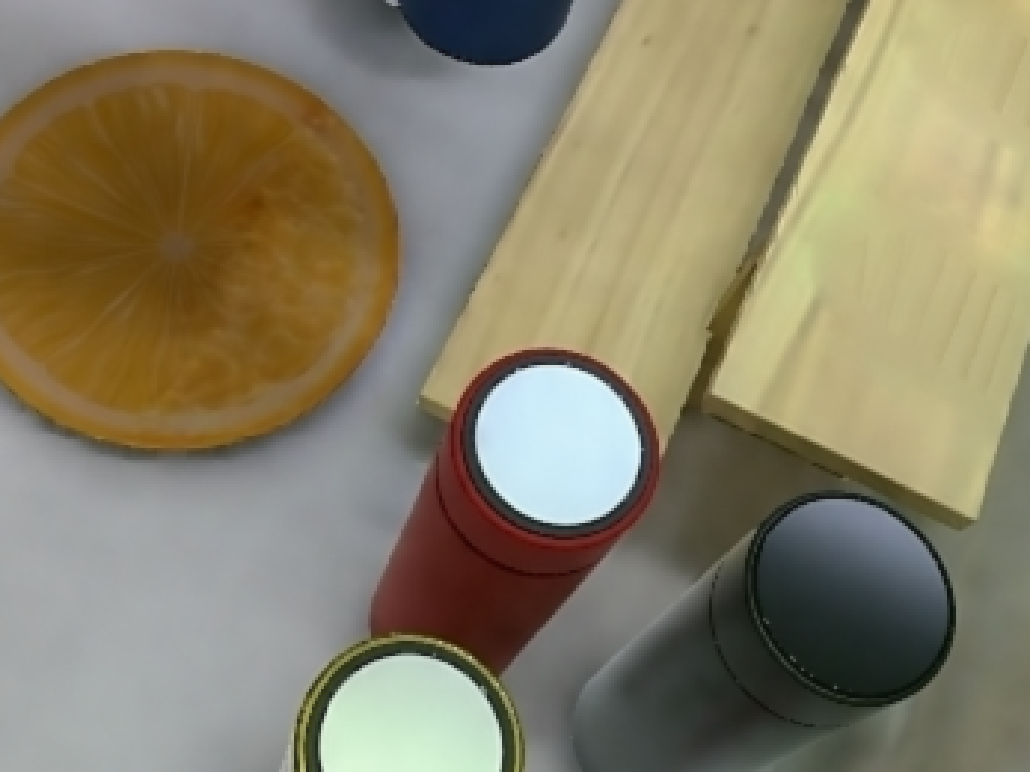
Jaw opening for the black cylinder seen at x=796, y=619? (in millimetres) Best guess: 70 mm.
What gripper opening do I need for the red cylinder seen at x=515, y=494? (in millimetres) I'd put it at 69 mm.
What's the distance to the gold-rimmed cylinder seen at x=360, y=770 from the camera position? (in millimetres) It's roughly 414 mm from the lens.
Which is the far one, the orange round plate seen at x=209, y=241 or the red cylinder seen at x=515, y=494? That's the orange round plate.
